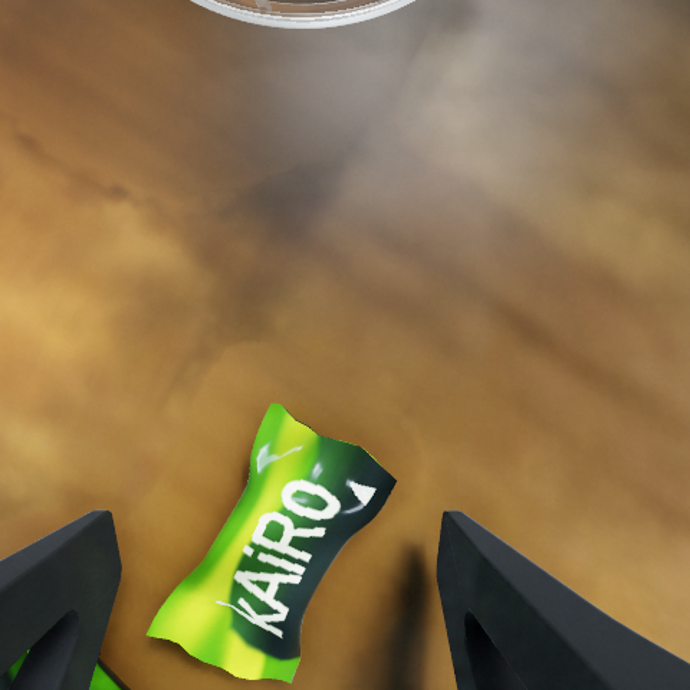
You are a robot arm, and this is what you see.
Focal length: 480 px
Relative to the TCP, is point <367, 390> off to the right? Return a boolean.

True

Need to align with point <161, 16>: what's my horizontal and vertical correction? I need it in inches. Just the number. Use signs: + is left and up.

(+1.0, +3.5)

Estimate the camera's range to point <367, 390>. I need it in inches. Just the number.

3.7

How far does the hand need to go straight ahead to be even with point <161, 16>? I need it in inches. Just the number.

2.1

